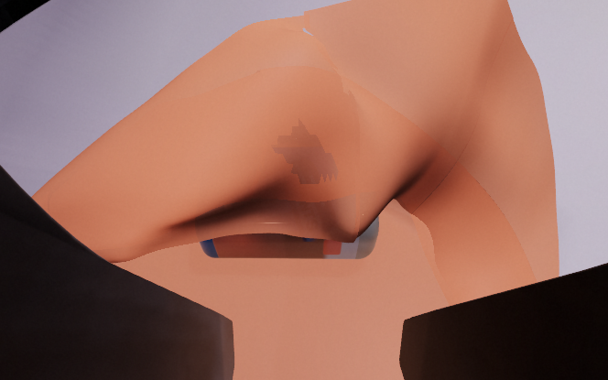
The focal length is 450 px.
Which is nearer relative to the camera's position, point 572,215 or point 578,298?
point 578,298

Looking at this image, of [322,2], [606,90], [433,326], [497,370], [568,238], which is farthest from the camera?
[322,2]

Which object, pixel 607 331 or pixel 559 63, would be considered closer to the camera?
pixel 607 331

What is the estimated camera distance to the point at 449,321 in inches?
2.74

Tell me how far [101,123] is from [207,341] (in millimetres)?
282

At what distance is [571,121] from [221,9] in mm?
288

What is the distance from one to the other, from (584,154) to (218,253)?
0.795 ft

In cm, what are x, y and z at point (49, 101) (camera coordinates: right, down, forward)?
(-18.7, -6.5, 32.0)

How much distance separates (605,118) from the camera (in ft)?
1.030

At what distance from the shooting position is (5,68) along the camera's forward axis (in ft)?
1.115

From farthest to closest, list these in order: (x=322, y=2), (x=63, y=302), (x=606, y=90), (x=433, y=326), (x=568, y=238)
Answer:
(x=322, y=2)
(x=606, y=90)
(x=568, y=238)
(x=433, y=326)
(x=63, y=302)

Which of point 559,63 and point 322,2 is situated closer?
point 559,63

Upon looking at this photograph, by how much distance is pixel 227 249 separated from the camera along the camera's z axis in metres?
0.229

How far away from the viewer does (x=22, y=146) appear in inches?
11.64

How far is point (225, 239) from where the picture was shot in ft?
0.726

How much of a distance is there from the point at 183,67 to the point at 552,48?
0.952 feet

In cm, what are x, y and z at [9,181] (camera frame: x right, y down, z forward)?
(-1.6, 0.0, 2.4)

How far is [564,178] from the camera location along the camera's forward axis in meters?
0.285

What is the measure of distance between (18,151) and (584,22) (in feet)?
1.466

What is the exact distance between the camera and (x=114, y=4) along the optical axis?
388 mm

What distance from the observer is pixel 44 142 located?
0.977ft

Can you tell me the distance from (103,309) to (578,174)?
31.6 centimetres

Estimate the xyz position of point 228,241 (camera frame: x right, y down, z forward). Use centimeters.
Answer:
(-3.8, 2.6, 22.2)
